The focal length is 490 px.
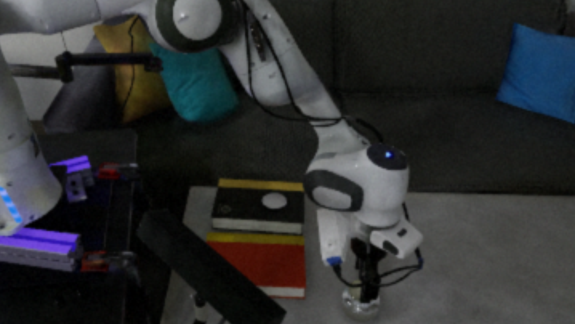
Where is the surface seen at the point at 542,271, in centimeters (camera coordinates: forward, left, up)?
(124.2, -58.9, -26.1)

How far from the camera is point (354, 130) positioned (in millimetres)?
971

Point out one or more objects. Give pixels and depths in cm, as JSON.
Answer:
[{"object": "black book", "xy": [241, 215], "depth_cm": 127.8}, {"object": "blue pillow", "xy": [566, 68], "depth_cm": 173.8}]

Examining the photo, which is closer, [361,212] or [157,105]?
[361,212]

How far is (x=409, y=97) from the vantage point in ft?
6.500

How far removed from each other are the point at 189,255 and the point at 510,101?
165.5 centimetres

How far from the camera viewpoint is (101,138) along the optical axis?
1.109 m

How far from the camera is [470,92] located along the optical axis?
1956 mm

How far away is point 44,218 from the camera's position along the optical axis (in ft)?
2.876

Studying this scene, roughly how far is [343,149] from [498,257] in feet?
1.942

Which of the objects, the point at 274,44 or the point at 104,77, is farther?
the point at 104,77

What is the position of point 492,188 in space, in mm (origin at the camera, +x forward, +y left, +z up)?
(1579, -605, -83)

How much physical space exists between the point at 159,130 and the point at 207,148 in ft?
0.664

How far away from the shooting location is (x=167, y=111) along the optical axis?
1756 millimetres

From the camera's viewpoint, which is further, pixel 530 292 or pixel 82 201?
pixel 530 292

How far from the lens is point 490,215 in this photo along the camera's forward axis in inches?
54.57

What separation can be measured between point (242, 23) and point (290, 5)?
3.516 feet

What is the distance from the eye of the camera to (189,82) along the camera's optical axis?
1.595 meters
